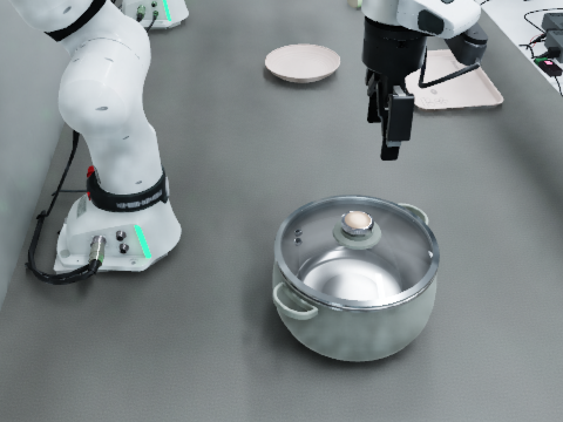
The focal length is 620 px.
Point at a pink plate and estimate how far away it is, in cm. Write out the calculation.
Location: (286, 67)
Edges: (265, 63), (340, 63)
Size in the image = 340 - 265 = 75 px
True size ≈ 20.0 cm
Distance = focal length · true size / size in the image = 620 · 20.0 / 75 = 165.3 cm
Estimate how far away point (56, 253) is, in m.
1.156
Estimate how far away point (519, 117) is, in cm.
147.2
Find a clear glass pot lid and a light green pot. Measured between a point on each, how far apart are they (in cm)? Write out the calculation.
Clear glass pot lid: pixel (347, 247), depth ≈ 89.8 cm
Light green pot: pixel (399, 329), depth ≈ 88.4 cm
Gap in the image plane ≈ 13.6 cm
Depth gap = 89.8 - 88.4 = 1.4 cm
Distance = √(gap in the image plane² + depth gap²) = √(13.6² + 1.4²) = 13.7 cm
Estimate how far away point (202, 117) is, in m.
1.515
